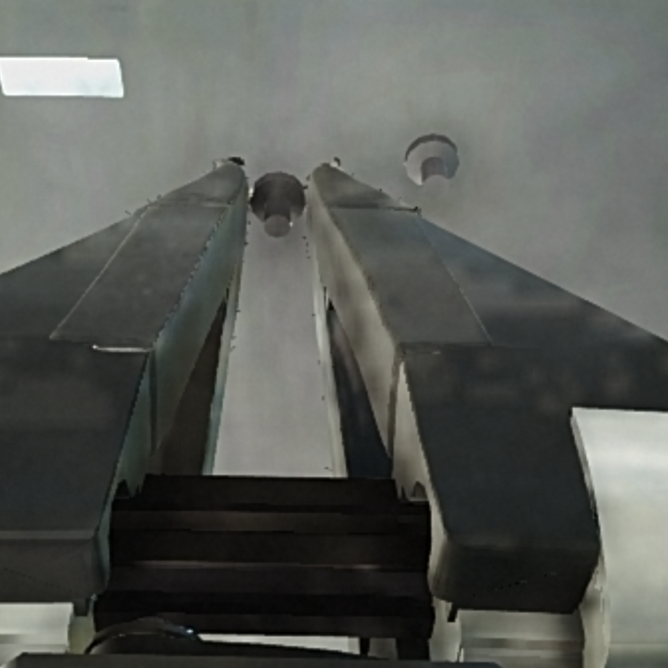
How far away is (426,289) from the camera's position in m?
0.104

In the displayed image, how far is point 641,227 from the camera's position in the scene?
18.1 cm

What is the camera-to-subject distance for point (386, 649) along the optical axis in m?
0.097

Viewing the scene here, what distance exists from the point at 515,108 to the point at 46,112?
71 mm

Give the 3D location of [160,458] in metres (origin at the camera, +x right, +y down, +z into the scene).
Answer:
(-0.021, 0.015, 0.126)

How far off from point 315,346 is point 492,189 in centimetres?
4.4

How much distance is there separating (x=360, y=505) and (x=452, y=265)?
0.033m

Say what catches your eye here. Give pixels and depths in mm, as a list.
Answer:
- flanged peg (281,207): 156 mm

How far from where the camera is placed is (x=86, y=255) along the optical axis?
112 mm

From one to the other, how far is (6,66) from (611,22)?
0.088 m

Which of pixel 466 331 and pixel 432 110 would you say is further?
pixel 432 110

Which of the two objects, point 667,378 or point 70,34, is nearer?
point 667,378

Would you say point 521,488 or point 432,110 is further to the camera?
point 432,110

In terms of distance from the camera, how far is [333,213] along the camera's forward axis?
13.2 cm

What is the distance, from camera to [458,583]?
0.076 metres

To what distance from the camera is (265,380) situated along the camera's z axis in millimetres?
203

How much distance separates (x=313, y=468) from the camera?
21.9 cm

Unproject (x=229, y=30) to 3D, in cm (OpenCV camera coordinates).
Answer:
(-1.5, -4.3, 15.6)
